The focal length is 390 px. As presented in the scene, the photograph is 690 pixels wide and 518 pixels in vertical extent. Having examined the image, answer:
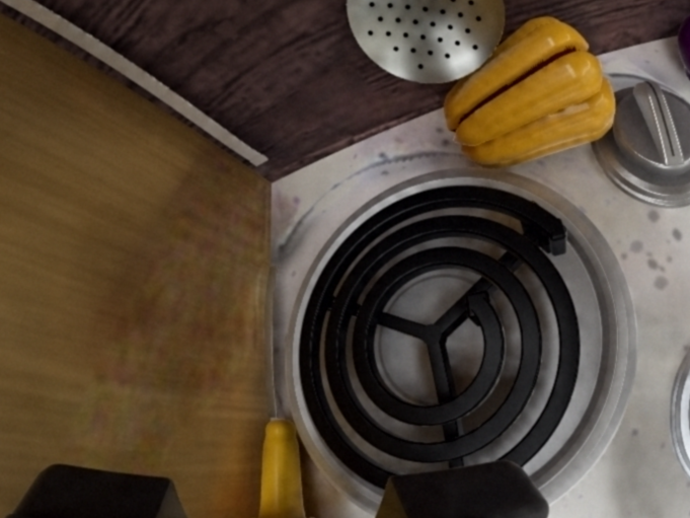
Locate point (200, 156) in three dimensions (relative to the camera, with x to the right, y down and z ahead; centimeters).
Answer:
(-6.8, -5.0, 17.2)

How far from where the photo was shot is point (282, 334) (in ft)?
0.58

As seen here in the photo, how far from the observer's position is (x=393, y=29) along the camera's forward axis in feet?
0.41

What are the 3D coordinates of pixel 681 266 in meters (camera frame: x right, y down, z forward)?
(0.116, -0.001, 0.099)

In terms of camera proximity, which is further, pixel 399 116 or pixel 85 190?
pixel 399 116

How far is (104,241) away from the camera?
0.382 ft

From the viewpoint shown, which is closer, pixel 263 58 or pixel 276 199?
pixel 263 58

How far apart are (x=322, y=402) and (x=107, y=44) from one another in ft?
0.54

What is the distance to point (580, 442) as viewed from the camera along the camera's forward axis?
0.09 m

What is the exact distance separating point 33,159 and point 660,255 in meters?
0.21

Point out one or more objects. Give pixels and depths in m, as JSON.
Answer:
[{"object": "hob knob", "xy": [664, 119], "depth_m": 0.099}, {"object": "thin flat strip", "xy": [267, 359], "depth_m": 0.170}, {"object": "yellow bell pepper", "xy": [550, 106], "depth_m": 0.107}, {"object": "yellow toy food", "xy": [281, 490], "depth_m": 0.129}, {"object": "silver slotted skimmer", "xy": [445, 3], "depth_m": 0.115}]

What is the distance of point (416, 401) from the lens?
128mm

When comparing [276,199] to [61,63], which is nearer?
[61,63]

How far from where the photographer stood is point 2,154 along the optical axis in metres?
0.09

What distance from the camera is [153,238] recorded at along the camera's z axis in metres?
0.14

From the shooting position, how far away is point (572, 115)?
10.6 cm

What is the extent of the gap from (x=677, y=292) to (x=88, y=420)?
0.635ft
